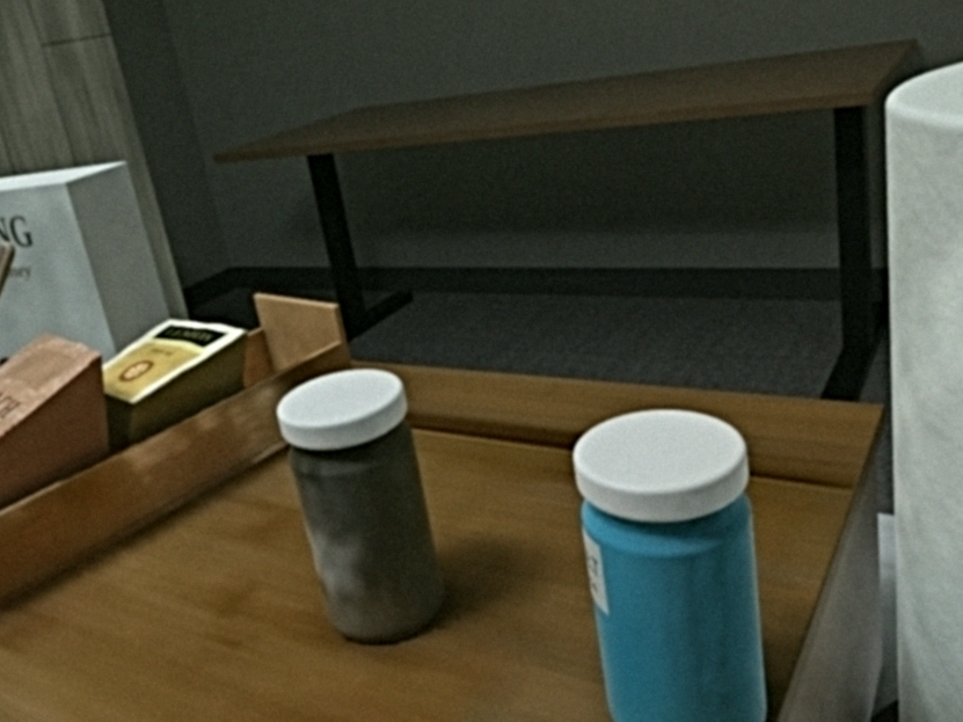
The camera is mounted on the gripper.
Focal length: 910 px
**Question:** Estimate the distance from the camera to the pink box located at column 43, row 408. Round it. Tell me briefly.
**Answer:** About 0.38 m from the camera.

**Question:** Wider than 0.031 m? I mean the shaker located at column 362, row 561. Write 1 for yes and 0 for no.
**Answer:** 1

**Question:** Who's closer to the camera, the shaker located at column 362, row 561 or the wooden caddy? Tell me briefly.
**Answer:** Going with the shaker.

